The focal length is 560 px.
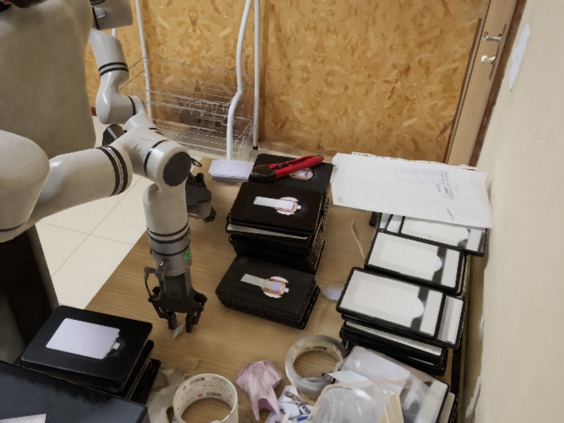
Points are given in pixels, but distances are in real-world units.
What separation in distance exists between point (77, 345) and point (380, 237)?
515 mm

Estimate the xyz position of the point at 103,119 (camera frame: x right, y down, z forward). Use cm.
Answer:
(-34.9, -18.0, 109.4)

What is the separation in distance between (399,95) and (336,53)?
332 mm

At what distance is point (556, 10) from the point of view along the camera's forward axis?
84.2 cm

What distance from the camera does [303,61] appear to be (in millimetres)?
2480

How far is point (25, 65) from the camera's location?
2.449ft

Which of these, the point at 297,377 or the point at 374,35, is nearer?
the point at 297,377

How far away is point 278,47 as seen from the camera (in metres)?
2.475

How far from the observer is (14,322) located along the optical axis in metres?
1.129

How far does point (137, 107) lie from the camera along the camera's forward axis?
1.120 metres

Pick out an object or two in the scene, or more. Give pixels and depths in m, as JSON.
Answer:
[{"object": "clear plastic bag", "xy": [359, 397], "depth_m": 0.712}, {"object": "pink cloth", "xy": [259, 385], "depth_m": 0.811}, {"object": "black case", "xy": [120, 349], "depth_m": 0.776}, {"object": "utility knife", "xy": [293, 167], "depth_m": 1.082}, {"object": "white paper sheets", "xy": [415, 180], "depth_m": 1.120}, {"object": "white faced case", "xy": [447, 262], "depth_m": 0.931}]

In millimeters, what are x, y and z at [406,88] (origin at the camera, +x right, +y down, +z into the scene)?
(538, -530, 2413)

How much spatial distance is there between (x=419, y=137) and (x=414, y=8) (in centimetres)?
57.3

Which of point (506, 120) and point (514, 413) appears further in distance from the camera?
point (506, 120)

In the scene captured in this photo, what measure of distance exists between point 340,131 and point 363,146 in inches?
5.11

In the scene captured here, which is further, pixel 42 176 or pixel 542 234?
pixel 542 234

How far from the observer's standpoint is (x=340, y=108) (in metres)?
2.563

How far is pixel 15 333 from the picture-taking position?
1.139 m
